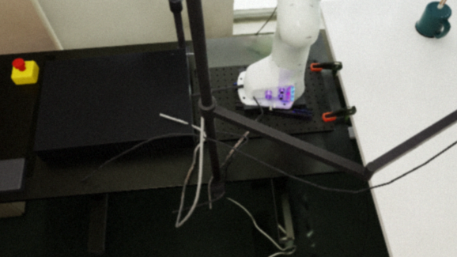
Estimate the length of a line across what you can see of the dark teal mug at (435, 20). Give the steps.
Actual size: about 11.8 cm
Endpoints: (422, 12), (449, 29)
Size in pixels = sqrt((449 - 422)^2 + (29 - 12)^2) = 32 px
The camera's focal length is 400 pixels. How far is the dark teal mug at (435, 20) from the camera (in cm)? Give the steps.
Distance from the camera = focal length * actual size / size in pixels = 400 * 11.8 / 32 = 147.5 cm
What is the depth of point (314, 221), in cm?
207.6
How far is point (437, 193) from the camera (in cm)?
124.5
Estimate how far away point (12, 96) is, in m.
1.377
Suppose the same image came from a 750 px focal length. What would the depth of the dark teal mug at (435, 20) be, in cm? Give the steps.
Distance from the camera = focal length * actual size / size in pixels = 750 * 11.8 / 32 = 276.6 cm
